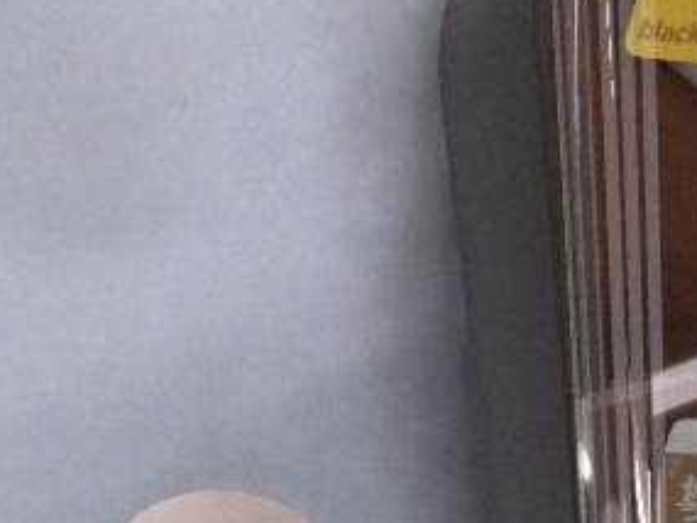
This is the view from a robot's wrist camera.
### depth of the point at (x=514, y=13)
5.2 inches

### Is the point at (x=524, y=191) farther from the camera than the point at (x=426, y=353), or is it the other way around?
The point at (x=426, y=353)

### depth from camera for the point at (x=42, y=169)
6.8 inches

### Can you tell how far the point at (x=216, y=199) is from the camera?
7.1 inches

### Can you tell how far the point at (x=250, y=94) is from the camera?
7.1 inches

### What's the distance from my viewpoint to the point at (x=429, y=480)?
7.9 inches

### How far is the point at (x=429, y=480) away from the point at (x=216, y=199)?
4.3 inches

